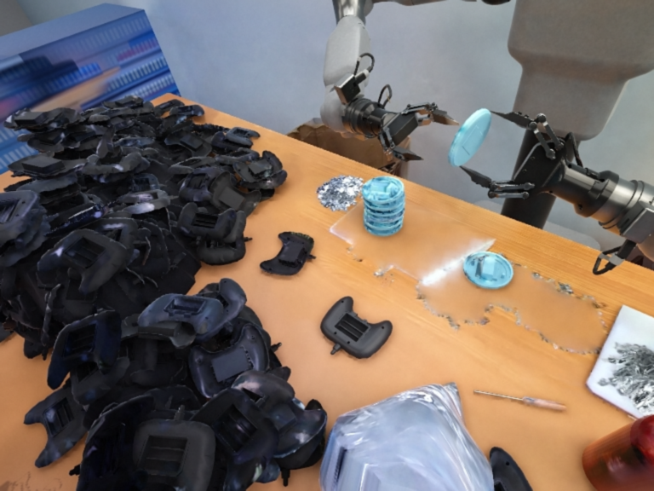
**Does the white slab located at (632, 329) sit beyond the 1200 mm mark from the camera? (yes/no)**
No

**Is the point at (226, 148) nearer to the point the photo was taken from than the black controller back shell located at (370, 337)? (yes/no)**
No

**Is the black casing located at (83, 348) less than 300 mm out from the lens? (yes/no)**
No

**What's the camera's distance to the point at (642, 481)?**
The camera is separated from the point at (642, 481) by 374 mm.

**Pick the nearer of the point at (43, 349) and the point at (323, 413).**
In this photo, of the point at (43, 349) and the point at (323, 413), the one closer to the camera is the point at (323, 413).

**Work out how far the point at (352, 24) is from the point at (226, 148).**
A string stretched from the point at (352, 24) to the point at (226, 148) would measure 492 mm.

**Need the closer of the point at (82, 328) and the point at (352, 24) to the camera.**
Of the two, the point at (82, 328) and the point at (352, 24), the one nearest the camera is the point at (82, 328).

